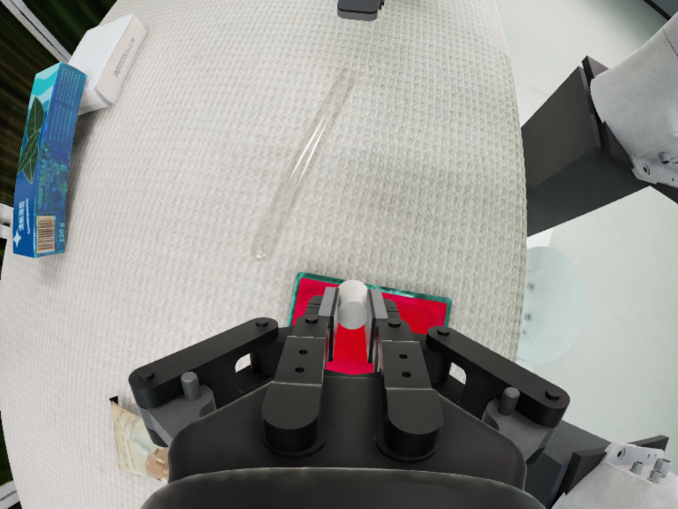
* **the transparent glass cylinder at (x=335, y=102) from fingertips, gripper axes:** 1.5 cm to the left, then 13.2 cm up, then 12.8 cm forward
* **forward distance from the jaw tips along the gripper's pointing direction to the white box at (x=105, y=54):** 13.9 cm
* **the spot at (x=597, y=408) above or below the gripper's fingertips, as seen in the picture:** below
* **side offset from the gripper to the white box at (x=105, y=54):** 29.3 cm to the left
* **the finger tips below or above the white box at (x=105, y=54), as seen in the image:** below
